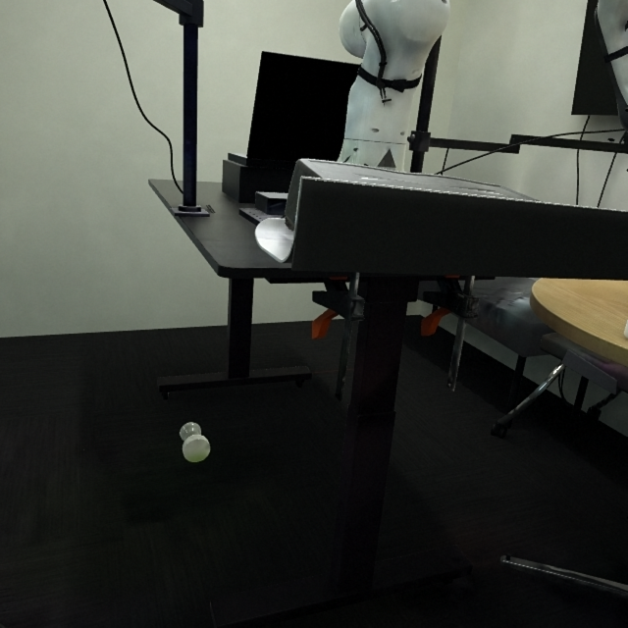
the translucent knob compared to the black desk at (238, 245), nearer - The translucent knob.
longest side of the translucent knob - 1.8 cm.
distance from the translucent knob at (191, 447) to the whiteboard marker tray at (493, 226) - 16.2 cm.
measured depth of the whiteboard marker tray - 24.5 cm.
